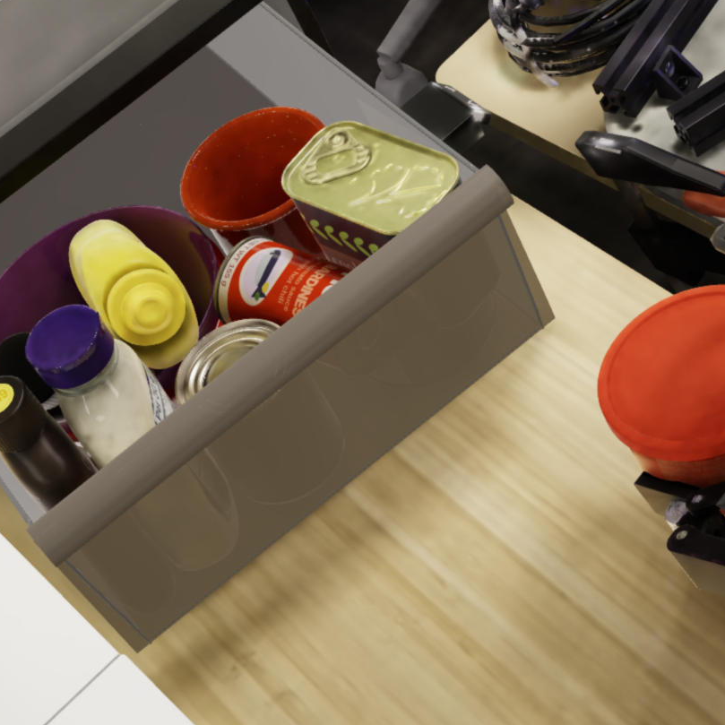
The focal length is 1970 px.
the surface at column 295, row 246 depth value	1119 mm.
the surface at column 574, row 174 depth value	2424 mm.
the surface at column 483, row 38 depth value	1361 mm.
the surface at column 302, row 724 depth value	978 mm.
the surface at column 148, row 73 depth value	1107 mm.
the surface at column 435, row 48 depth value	2688 mm.
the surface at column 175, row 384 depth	1038 mm.
